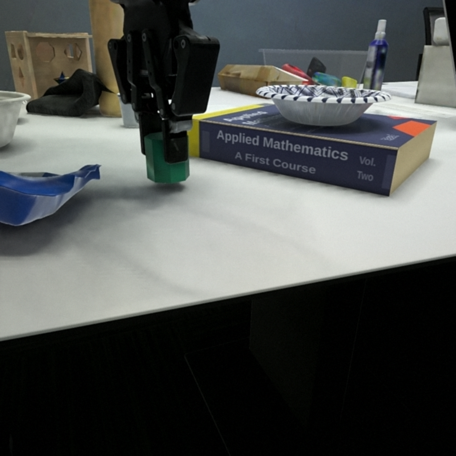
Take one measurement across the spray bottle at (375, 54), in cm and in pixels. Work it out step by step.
Actual size ≈ 4.7 cm
Endpoints: (367, 53), (386, 56)
Size in the image = sqrt((386 - 367)^2 + (56 - 53)^2) = 19 px
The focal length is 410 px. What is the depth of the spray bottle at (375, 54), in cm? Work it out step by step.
Distance from the camera = focal length * actual size / size in the image = 410 * 4.7 / 19 = 101.4 cm
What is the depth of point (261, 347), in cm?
121.2
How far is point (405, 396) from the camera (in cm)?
115.6
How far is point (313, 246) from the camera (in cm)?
27.8
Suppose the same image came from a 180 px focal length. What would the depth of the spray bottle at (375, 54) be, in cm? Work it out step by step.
Distance from the camera = focal length * actual size / size in the image = 180 * 4.7 / 19 = 44.5 cm
